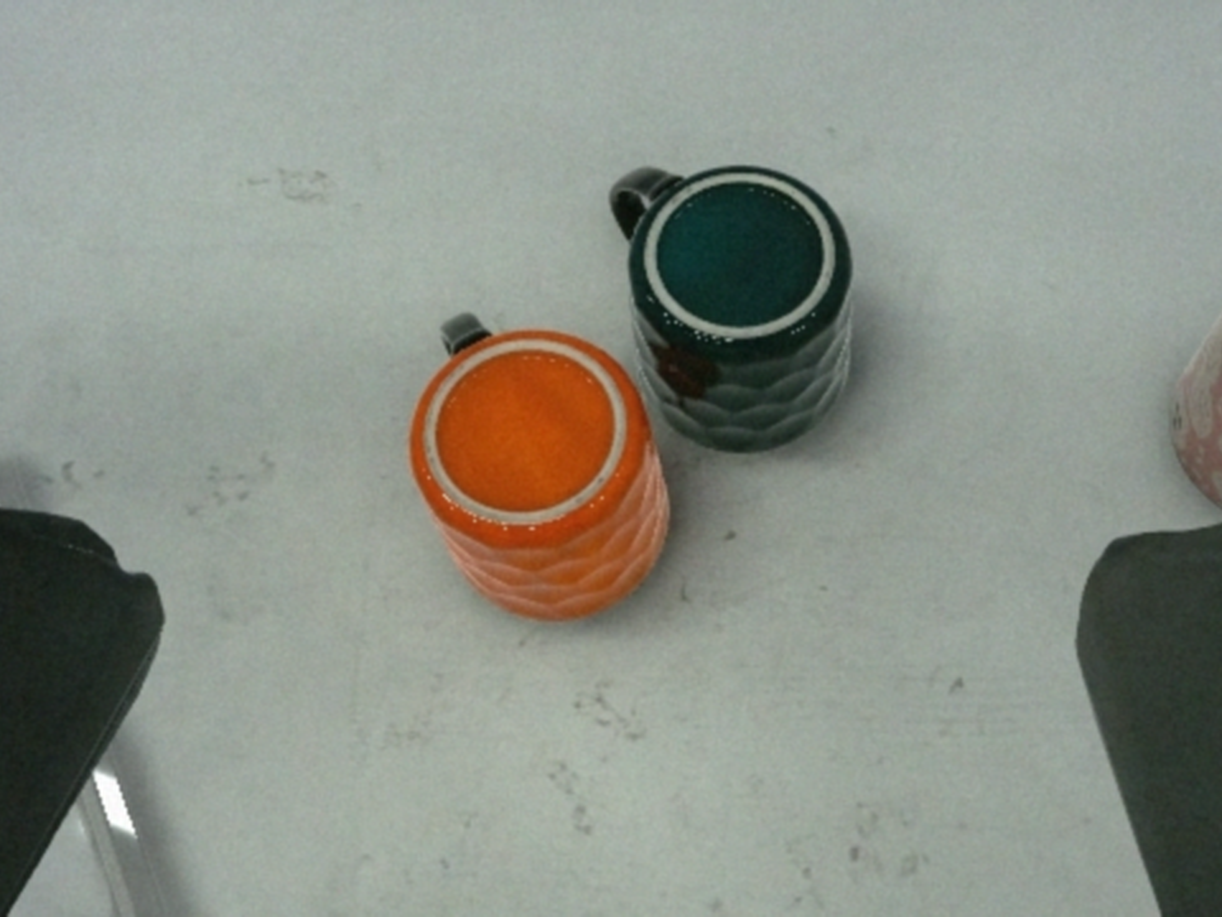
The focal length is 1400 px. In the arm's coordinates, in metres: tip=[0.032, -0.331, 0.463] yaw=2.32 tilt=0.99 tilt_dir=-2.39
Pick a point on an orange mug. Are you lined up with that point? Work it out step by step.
Orange mug: pixel (535, 421)
Going straight down, the gripper lands at: (724, 902)
Offset right in the picture: about -0.066 m
Offset up in the picture: about 0.153 m
Picture right, in the arm's axes = (cos(yaw), sin(yaw)) = (cos(2.32), sin(2.32)) = (-0.681, 0.732)
Picture up, in the arm's axes = (-sin(yaw), cos(yaw)) = (-0.732, -0.681)
Move = offset right * picture right + offset up * picture up = -0.066 * (-0.681, 0.732) + 0.153 * (-0.732, -0.681) = (-0.067, -0.153) m
Goal = tip + move = (0.032, -0.331) + (-0.067, -0.153) = (-0.035, -0.484) m
Distance to move = sqrt((-0.067)^2 + (-0.153)^2) = 0.167 m
Lined up (within 0.02 m)? 0.167 >= 0.02, so no
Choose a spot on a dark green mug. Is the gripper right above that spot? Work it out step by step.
Dark green mug: pixel (757, 276)
Going straight down, the gripper lands at: (724, 902)
Offset right in the picture: about 0.011 m
Offset up in the picture: about 0.211 m
Picture right, in the arm's axes = (cos(yaw), sin(yaw)) = (cos(2.32), sin(2.32)) = (-0.681, 0.732)
Picture up, in the arm's axes = (-sin(yaw), cos(yaw)) = (-0.732, -0.681)
Move = offset right * picture right + offset up * picture up = 0.011 * (-0.681, 0.732) + 0.211 * (-0.732, -0.681) = (-0.162, -0.136) m
Goal = tip + move = (0.032, -0.331) + (-0.162, -0.136) = (-0.130, -0.467) m
Distance to move = sqrt((-0.162)^2 + (-0.136)^2) = 0.212 m
Lined up (within 0.02 m)? 0.212 >= 0.02, so no
